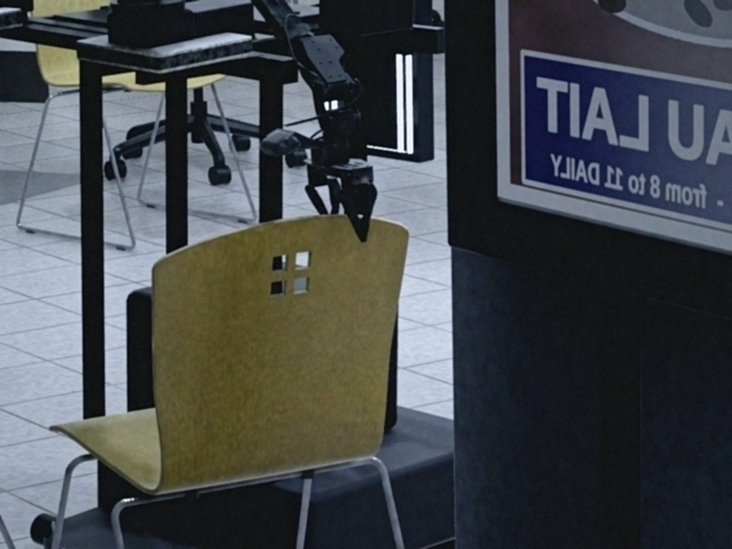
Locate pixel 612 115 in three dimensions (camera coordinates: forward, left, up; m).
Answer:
(3.527, -0.293, 0.190)

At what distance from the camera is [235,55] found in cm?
475.7

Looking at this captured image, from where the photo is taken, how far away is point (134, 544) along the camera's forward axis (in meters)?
5.328

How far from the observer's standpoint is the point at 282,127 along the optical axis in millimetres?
5103

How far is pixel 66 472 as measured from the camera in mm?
4590

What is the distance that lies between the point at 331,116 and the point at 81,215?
1252 millimetres

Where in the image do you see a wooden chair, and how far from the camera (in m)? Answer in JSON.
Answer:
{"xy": [247, 371], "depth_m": 4.355}

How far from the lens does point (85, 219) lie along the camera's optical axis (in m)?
5.440

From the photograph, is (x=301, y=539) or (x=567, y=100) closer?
(x=567, y=100)

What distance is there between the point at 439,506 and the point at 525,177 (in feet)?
5.949

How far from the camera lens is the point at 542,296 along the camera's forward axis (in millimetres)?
3705

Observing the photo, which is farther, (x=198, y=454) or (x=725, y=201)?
(x=198, y=454)

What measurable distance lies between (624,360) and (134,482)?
3.450 ft

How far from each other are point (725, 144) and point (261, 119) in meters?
1.816

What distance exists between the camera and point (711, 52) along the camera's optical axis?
3366mm

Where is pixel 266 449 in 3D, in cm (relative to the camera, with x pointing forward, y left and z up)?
(442.2, 14.8, -26.1)

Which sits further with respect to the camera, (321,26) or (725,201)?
(321,26)

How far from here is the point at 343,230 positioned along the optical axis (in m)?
4.339
